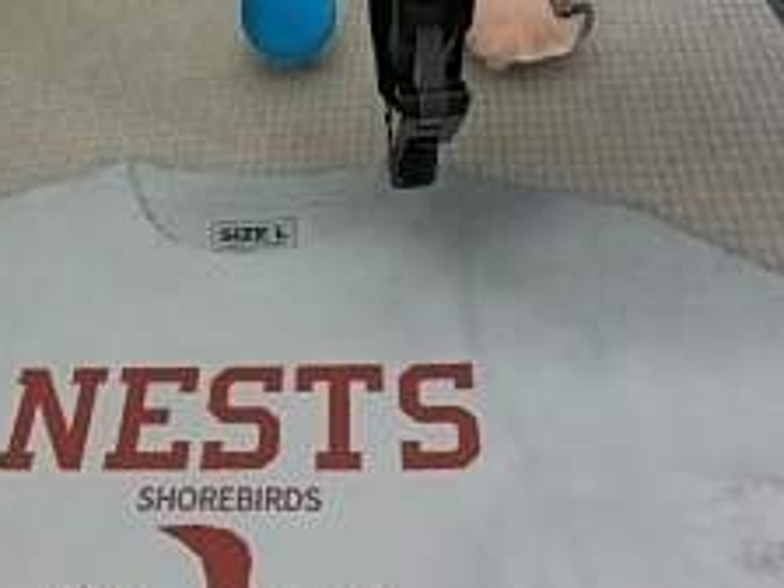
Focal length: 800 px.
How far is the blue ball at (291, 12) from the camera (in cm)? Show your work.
Physical size ~ 6.1 cm
Edges: (241, 12), (336, 12)
Apparent size = 336 - 241 = 95 px
Depth = focal length * physical size / apparent size = 800 * 6.1 / 95 = 51.4 cm
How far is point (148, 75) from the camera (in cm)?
56.9
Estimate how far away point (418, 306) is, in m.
0.421
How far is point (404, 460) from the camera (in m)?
0.371
